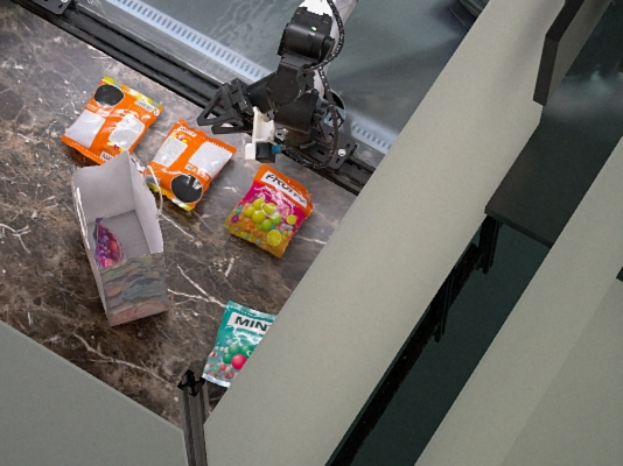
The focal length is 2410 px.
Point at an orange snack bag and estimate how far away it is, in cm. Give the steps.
Position in the image: (111, 107)
Opposite edges: (88, 157), (134, 90)
Size in pixels = √((134 − 88)² + (157 − 90)²) = 81 px
True size ≈ 15.7 cm
Distance = focal length × true size ÷ size in pixels = 2410 × 15.7 ÷ 81 = 467.1 cm
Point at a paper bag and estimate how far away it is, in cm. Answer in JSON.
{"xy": [123, 182], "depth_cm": 424.8}
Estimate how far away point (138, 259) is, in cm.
405.8
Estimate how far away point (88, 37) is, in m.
4.528
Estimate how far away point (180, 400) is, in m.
3.288
